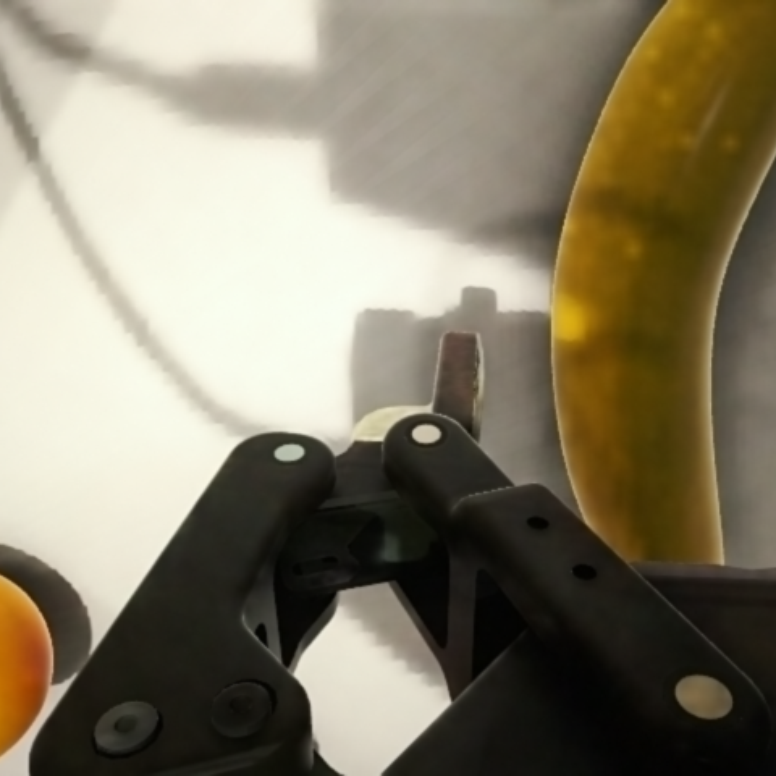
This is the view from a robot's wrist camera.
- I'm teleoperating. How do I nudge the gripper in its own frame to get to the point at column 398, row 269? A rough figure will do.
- I'd say 5 cm to the left, 1 cm up and 4 cm forward.
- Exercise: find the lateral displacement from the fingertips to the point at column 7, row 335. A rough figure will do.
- Just about 15 cm to the left.
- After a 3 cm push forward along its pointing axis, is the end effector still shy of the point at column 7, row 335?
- yes
